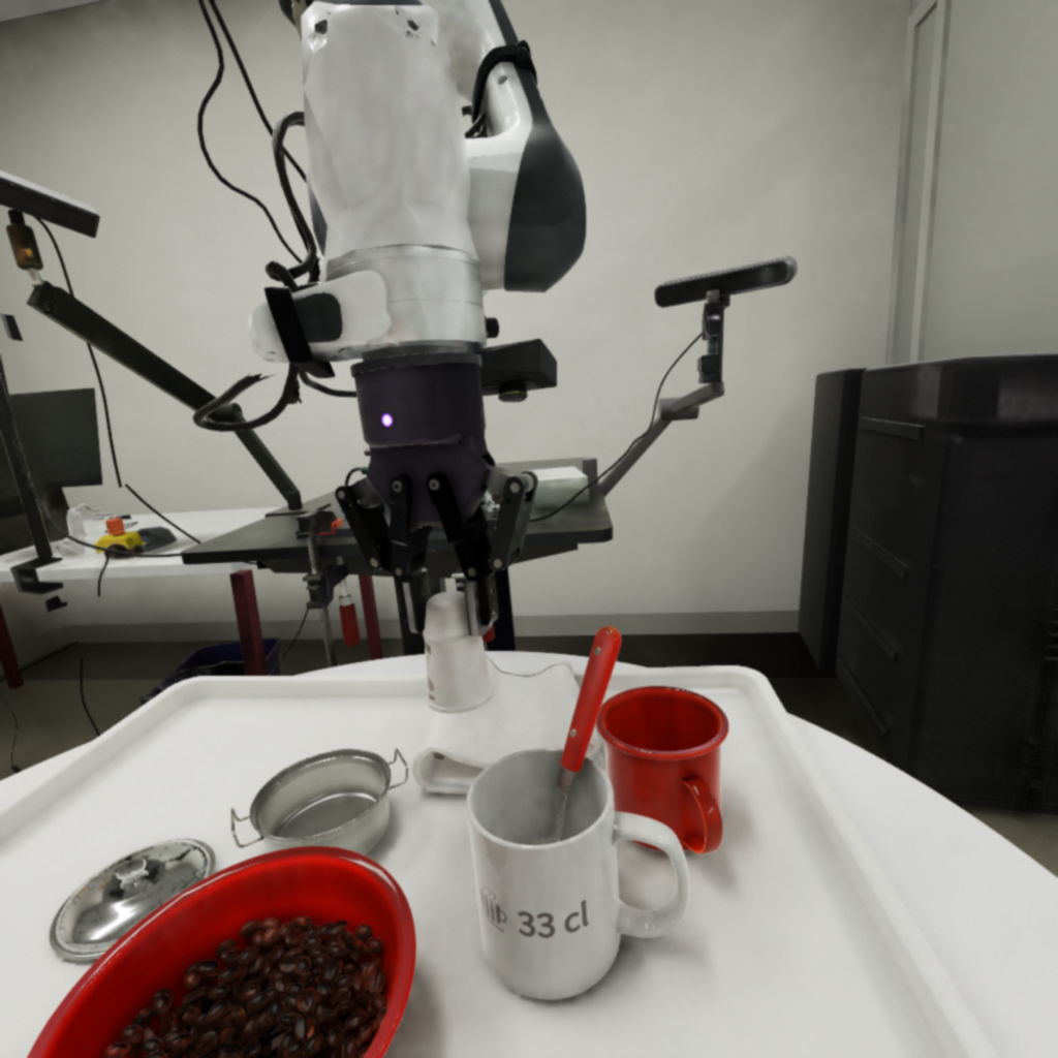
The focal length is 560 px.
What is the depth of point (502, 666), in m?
0.691
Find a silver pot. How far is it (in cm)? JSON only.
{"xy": [294, 802], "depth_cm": 45.1}
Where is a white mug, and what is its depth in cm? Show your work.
Location: (535, 934)
Edges: (475, 882), (684, 856)
Size in pixels = √((684 − 475)² + (882 − 856)²) = 211 px
Real size ≈ 11.2 cm
Distance = focal length × real size ÷ size in pixels = 560 × 11.2 ÷ 211 = 29.7 cm
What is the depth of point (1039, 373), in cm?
113.6
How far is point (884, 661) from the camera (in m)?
1.538
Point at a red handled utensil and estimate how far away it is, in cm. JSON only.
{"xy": [608, 634], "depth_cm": 33.7}
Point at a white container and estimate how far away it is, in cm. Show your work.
Location: (459, 653)
Edges: (453, 591), (461, 712)
Size in pixels = √((461 − 453)² + (712 − 591)²) = 121 px
Real size ≈ 7.8 cm
Distance = focal length × real size ÷ size in pixels = 560 × 7.8 ÷ 121 = 36.1 cm
